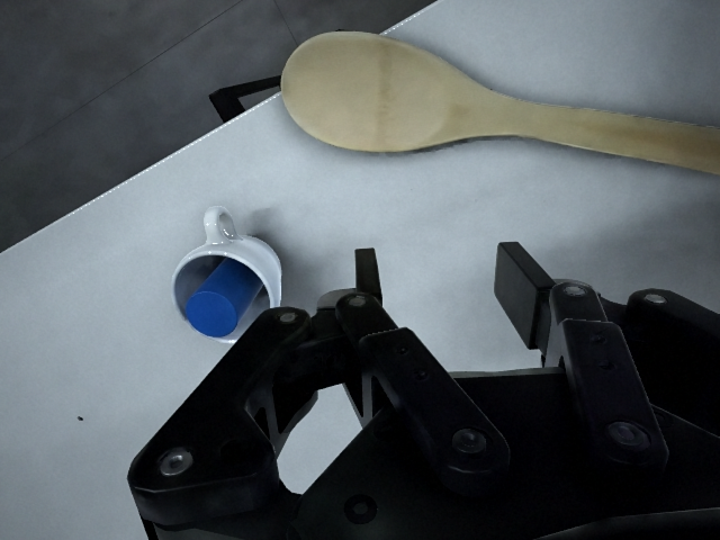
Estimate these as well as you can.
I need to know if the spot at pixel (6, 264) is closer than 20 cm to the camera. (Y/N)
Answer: N
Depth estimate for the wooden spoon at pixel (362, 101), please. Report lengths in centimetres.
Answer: 25.3 cm
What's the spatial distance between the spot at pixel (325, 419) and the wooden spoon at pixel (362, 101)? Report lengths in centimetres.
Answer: 23.8 cm
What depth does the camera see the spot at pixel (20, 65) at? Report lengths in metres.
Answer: 1.125 m
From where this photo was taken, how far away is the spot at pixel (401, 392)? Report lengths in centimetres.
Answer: 8.6 cm
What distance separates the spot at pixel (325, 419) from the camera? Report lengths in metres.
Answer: 0.366 m
